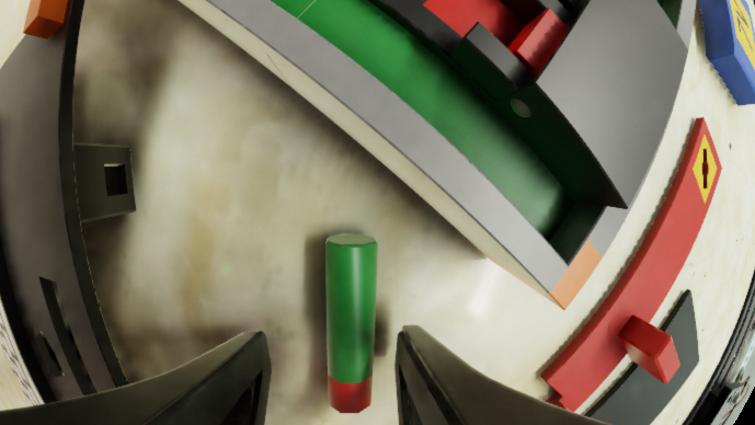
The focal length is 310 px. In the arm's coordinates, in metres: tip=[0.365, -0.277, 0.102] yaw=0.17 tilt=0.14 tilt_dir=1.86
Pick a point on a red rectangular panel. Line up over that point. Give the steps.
Red rectangular panel: pixel (682, 205)
Where the gripper would land: (328, 334)
Gap right in the picture ≈ 0.138 m
Gap up in the picture ≈ 0.034 m
Picture right, in the arm's axes = (cos(yaw), sin(yaw)) = (cos(0.17), sin(0.17)) = (0.986, 0.169)
Picture up, in the arm's axes = (-sin(yaw), cos(yaw)) = (-0.169, 0.986)
Move = gap right × picture right + gap up × picture up = 0.138 × (0.986, 0.169) + 0.034 × (-0.169, 0.986) = (0.130, 0.057) m
Goal = tip + move = (0.365, -0.277) + (0.130, 0.057) = (0.495, -0.220) m
Distance to move = √(0.130² + 0.057²) = 0.142 m
Lined up before moving (within 0.02 m)? 0.142 ≥ 0.02, so no
